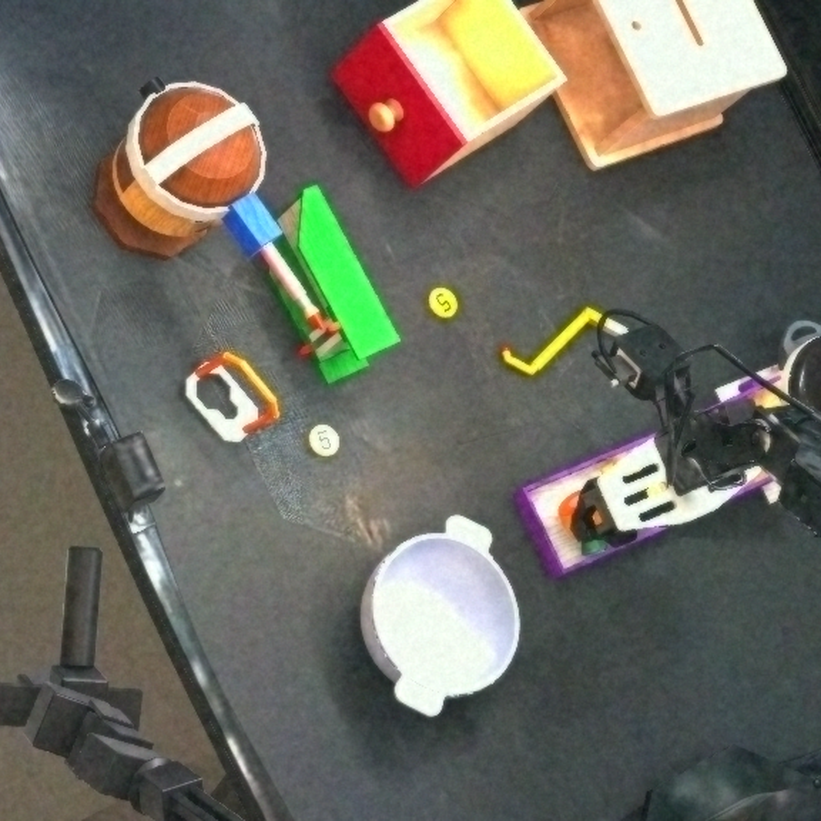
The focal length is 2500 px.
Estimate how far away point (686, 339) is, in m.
2.064
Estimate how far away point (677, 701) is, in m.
1.949
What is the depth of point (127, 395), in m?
1.816
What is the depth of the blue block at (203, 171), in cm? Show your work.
Actual size: about 9.3 cm
Edge pixels: (179, 215), (243, 102)
Apparent size = sqrt((243 - 179)^2 + (215 - 102)^2) = 130 px
Depth = focal length * actual size / apparent size = 2500 * 9.3 / 130 = 178.8 cm
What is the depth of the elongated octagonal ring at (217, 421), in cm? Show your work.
Actual size: about 6.2 cm
Edge pixels: (203, 363), (257, 428)
Apparent size = sqrt((257 - 203)^2 + (428 - 363)^2) = 85 px
Depth = focal length * actual size / apparent size = 2500 * 6.2 / 85 = 182.4 cm
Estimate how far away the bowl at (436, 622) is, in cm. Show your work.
Actual size: about 12.1 cm
Edge pixels: (401, 543), (483, 689)
Apparent size = sqrt((483 - 401)^2 + (689 - 543)^2) = 167 px
Depth = focal length * actual size / apparent size = 2500 * 12.1 / 167 = 181.1 cm
